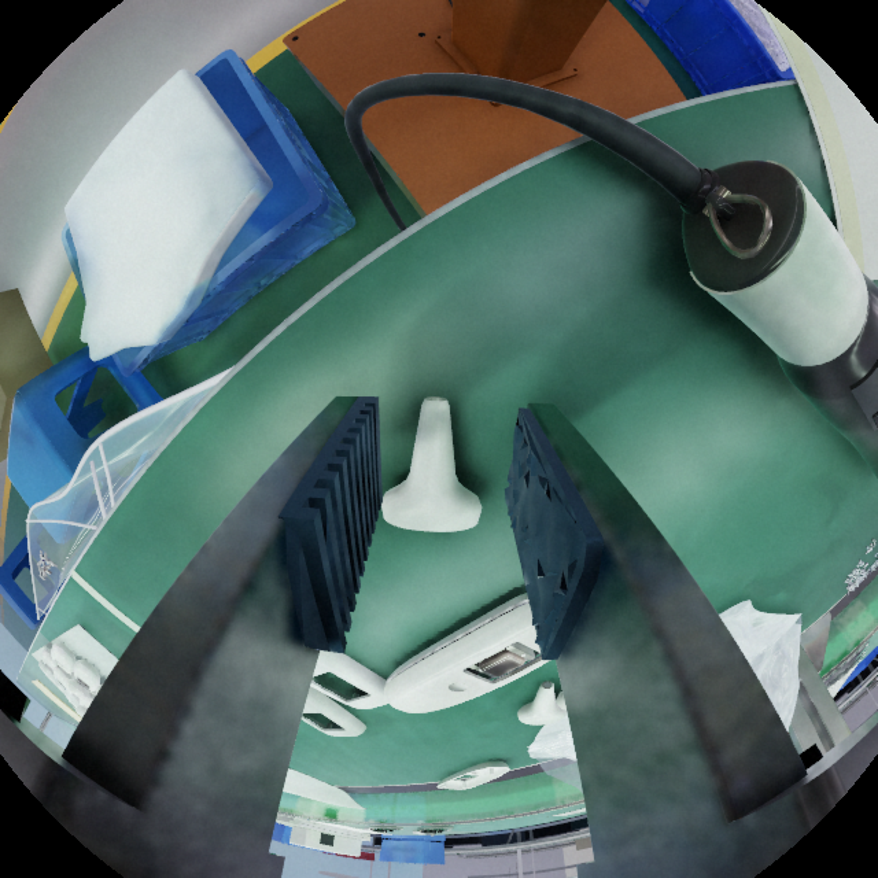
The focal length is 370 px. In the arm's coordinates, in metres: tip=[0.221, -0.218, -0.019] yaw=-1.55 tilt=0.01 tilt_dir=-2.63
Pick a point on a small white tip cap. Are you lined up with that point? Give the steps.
Small white tip cap: at (435, 511)
Going straight down, the gripper lands at: (443, 427)
Offset right in the picture: about -0.001 m
Offset up in the picture: about -0.021 m
Picture right, in the arm's axes = (cos(yaw), sin(yaw)) = (cos(-1.55), sin(-1.55)) = (0.021, -1.000)
Picture up, in the arm's axes = (-sin(yaw), cos(yaw)) = (1.000, 0.021)
Move = offset right * picture right + offset up * picture up = -0.001 * (0.021, -1.000) + (-0.021) * (1.000, 0.021) = (-0.021, 0.001) m
New position = tip + move = (0.221, -0.218) + (-0.021, 0.001) = (0.200, -0.217) m
Length of the move = sqrt((-0.021)^2 + 0.001^2) = 0.021 m
Lined up (within 0.02 m)? 0.021 >= 0.02, so no
